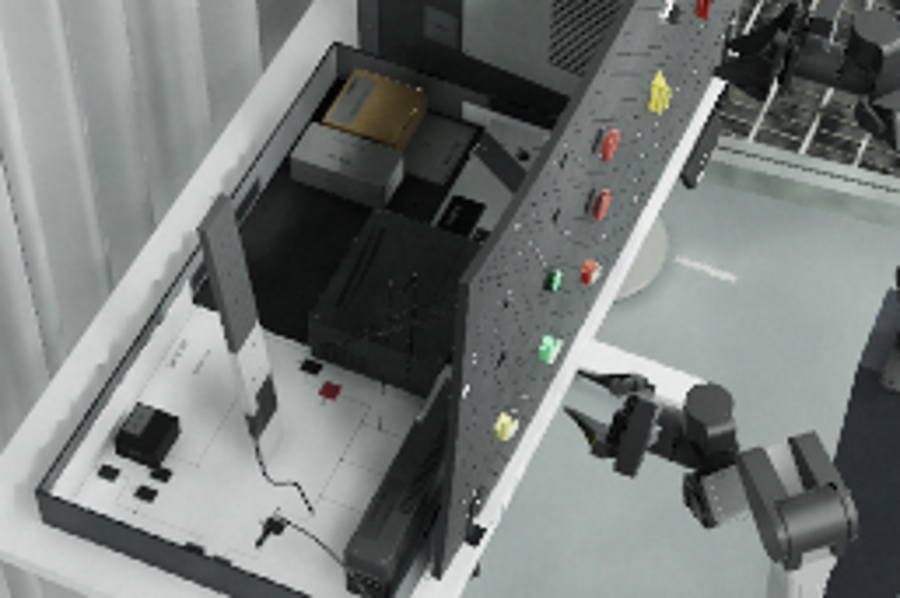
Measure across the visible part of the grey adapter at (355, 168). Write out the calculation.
Real size ~ 15.0 cm
Edge pixels: (294, 148), (399, 183)
Size in pixels = sqrt((399 - 294)**2 + (183 - 148)**2) = 111 px
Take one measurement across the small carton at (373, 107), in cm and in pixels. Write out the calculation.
Real size ~ 12.3 cm
Edge pixels: (336, 95), (420, 124)
Size in pixels = sqrt((420 - 336)**2 + (124 - 95)**2) = 89 px
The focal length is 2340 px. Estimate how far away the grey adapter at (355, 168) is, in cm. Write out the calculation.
Distance = focal length * real size / size in pixels = 2340 * 15.0 / 111 = 316.2 cm
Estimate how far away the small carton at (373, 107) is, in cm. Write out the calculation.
Distance = focal length * real size / size in pixels = 2340 * 12.3 / 89 = 323.4 cm
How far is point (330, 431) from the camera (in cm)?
295.2
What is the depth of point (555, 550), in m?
3.838
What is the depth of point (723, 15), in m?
3.243
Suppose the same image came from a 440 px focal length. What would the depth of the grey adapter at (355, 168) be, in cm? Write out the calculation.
Distance = focal length * real size / size in pixels = 440 * 15.0 / 111 = 59.5 cm
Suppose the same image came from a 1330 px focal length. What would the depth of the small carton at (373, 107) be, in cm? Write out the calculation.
Distance = focal length * real size / size in pixels = 1330 * 12.3 / 89 = 183.8 cm
